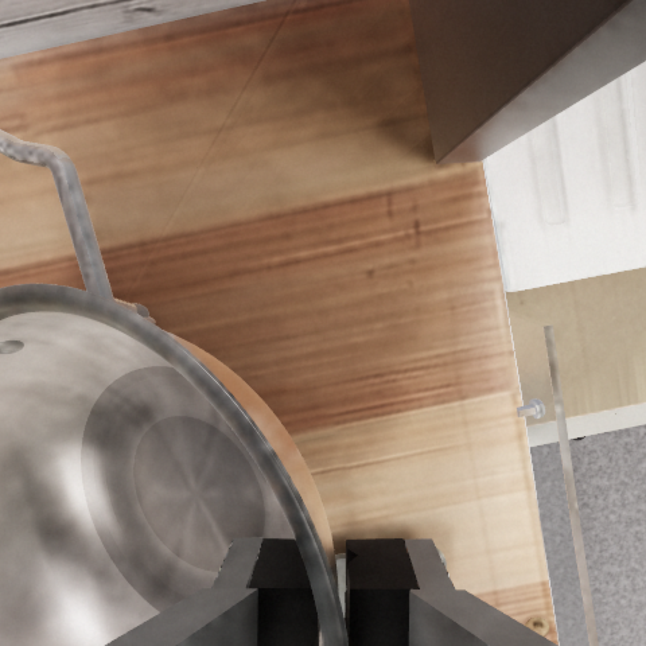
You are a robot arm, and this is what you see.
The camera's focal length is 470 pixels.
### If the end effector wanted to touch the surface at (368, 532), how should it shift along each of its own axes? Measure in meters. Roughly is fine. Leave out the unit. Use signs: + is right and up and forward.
(0.01, -0.02, 0.06)

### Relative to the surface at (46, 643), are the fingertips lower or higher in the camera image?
Higher

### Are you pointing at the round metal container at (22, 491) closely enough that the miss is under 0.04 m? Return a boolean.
False

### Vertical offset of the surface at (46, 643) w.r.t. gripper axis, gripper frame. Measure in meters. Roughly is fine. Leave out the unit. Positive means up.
-0.03

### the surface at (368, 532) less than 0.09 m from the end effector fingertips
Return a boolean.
True

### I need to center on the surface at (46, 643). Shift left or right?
left

